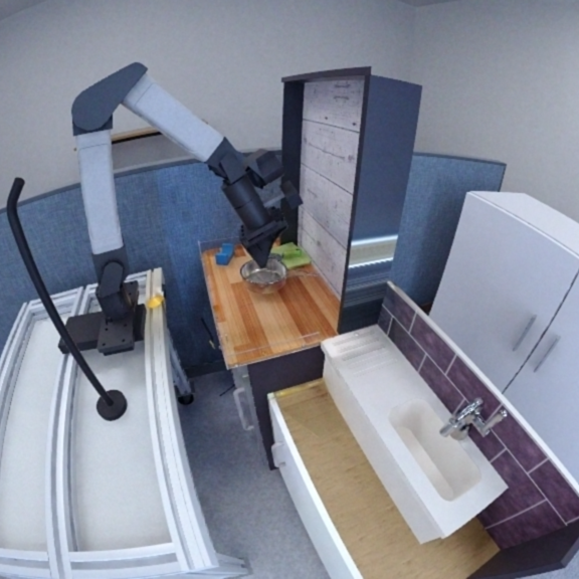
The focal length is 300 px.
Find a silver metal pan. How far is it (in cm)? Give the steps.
Pixel: (267, 284)
Endpoints: (242, 277), (318, 272)
Apparent size = √((318 - 242)² + (277 - 272)²) = 76 px
Actual size ≈ 16.0 cm
Depth = focal length · actual size / apparent size = 300 · 16.0 / 76 = 63.2 cm
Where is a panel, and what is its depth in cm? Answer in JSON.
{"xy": [241, 395], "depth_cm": 72.0}
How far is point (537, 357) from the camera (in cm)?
72.6
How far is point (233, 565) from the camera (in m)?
0.443
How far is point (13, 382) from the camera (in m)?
0.377
